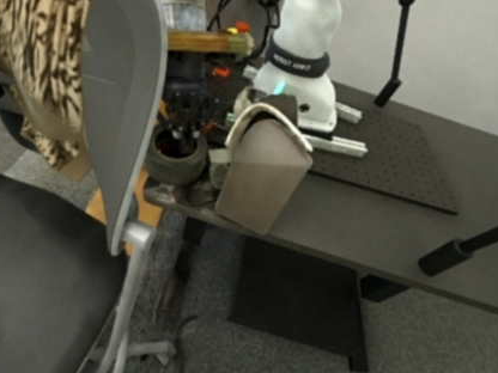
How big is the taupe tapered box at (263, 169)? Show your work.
True span ≈ 22.2 cm
Endpoints: (250, 229), (282, 93)
Apparent span = √((282 − 250)² + (229 − 93)²) = 140 px
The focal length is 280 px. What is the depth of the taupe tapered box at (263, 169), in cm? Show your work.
Distance from the camera = focal length × true span / apparent span = 280 × 22.2 / 140 = 44.4 cm
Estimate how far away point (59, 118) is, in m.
0.299
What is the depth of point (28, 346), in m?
0.370
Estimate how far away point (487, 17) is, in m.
1.036
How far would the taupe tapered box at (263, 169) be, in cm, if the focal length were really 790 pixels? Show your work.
Distance from the camera = focal length × true span / apparent span = 790 × 22.2 / 140 = 125.3 cm
